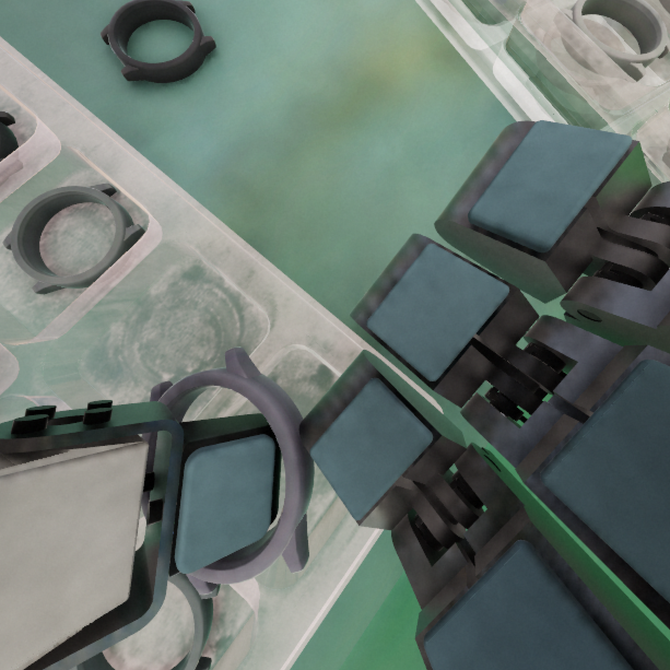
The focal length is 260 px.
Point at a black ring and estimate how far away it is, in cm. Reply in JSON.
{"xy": [148, 9], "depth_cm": 15.4}
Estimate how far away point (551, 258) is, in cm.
4.5
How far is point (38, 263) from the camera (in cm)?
12.7
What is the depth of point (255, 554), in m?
0.06
